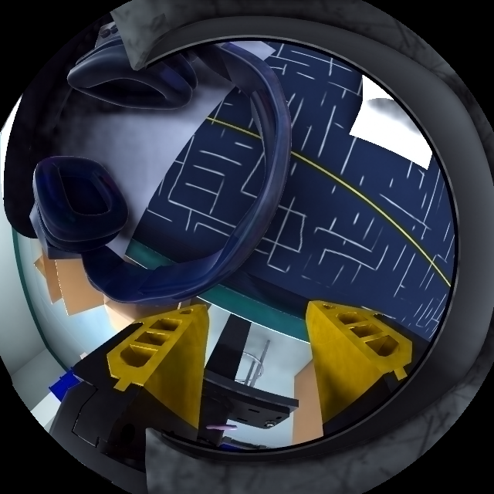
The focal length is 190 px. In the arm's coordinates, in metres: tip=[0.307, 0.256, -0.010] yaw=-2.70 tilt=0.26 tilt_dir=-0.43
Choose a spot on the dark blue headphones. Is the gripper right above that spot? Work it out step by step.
Dark blue headphones: pixel (93, 207)
Spot straight below the gripper: (266, 276)
Error right in the picture ~ -0.136 m
Error up in the picture ~ 0.064 m
Picture right, in the arm's axes = (cos(yaw), sin(yaw)) = (cos(-2.70), sin(-2.70)) = (-0.904, -0.427)
Picture up, in the arm's axes = (-sin(yaw), cos(yaw)) = (0.427, -0.904)
Move = error right * picture right + error up * picture up = -0.136 * (-0.904, -0.427) + 0.064 * (0.427, -0.904) = (0.150, 0.000) m
New position = tip + move = (0.307, 0.256) + (0.150, 0.000) = (0.457, 0.256) m
Length of the move = sqrt(0.150**2 + 0.000**2) = 0.150 m
Lined up (within 0.02 m)? 0.150 >= 0.02, so no
